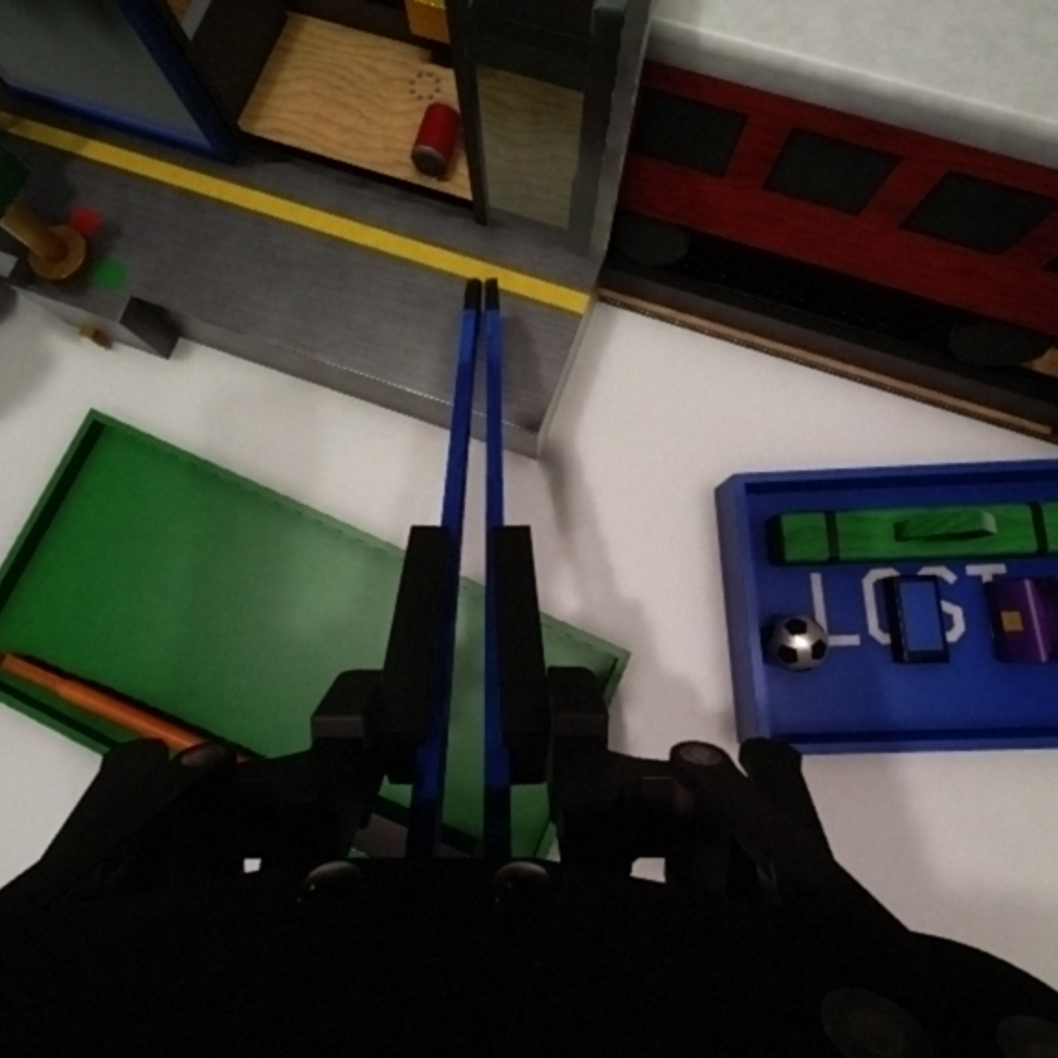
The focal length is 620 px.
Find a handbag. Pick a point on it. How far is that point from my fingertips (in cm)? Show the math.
Where the fingertips would meet: at (464, 728), depth ≈ 10.5 cm
Handbag: at (1025, 607), depth ≈ 23.1 cm
Ahead = object depth - fingertip depth = 23.1 - 10.5 = 12.6 cm
Right of the fingertips ≈ 20.1 cm
Down from the fingertips ≈ -0.5 cm
Distance = √(ahead² + right² + down²) = √(12.6² + 20.1² + (-0.5)²) = 23.7 cm
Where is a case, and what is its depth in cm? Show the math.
Location: (1022, 524)
Opposite edges: (926, 507), (928, 561)
Span in the image = √((928 - 926)² + (561 - 507)²) = 54 px
Actual span ≈ 2.1 cm
Distance from the camera = focal length × actual span / span in the image = 620 × 2.1 / 54 = 24.1 cm
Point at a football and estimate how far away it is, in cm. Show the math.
Location: (794, 641)
Opposite edges: (797, 613), (797, 671)
Span in the image = 671 - 613 = 58 px
Actual span ≈ 2.2 cm
Distance from the camera = focal length × actual span / span in the image = 620 × 2.2 / 58 = 23.5 cm
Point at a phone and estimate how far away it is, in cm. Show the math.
Location: (910, 636)
Opposite edges: (909, 575), (921, 662)
Span in the image = √((921 - 909)² + (662 - 575)²) = 88 px
Actual span ≈ 3.4 cm
Distance from the camera = focal length × actual span / span in the image = 620 × 3.4 / 88 = 24.0 cm
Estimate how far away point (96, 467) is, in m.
0.276
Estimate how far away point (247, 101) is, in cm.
30.3
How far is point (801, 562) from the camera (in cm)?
23.9
